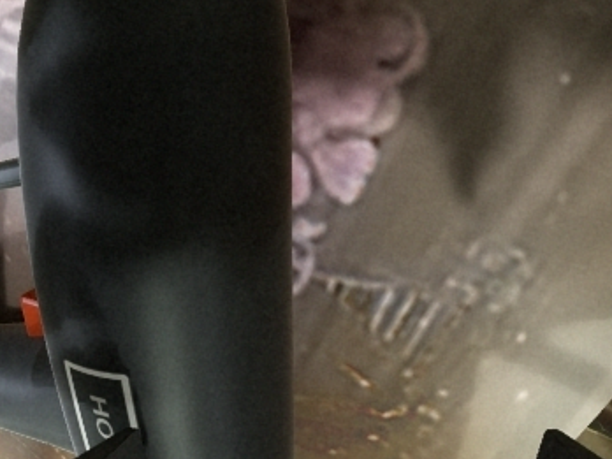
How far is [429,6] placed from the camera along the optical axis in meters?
0.136

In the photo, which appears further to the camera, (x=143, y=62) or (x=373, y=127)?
(x=373, y=127)

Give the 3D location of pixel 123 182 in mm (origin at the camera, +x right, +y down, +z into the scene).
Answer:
(-35, -9, 100)

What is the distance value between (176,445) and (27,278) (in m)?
0.126

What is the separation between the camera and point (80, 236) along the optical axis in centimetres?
10.3

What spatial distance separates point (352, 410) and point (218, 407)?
7.6 centimetres

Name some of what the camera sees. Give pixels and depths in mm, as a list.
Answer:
- black heat gun (164, 174): 101 mm

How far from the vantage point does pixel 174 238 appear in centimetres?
10.5

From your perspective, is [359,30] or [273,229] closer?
[273,229]

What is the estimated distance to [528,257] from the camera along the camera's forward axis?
149 millimetres

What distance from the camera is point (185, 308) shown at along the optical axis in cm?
11.0

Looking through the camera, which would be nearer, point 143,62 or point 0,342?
point 143,62

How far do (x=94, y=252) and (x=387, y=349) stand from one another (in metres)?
0.103

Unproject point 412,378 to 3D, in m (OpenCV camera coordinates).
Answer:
(0.035, 0.050, 0.172)

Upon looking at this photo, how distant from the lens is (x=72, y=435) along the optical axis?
0.131 m

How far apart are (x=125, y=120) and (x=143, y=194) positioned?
0.015 m

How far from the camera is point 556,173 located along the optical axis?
0.140 metres

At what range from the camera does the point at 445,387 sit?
0.170 meters
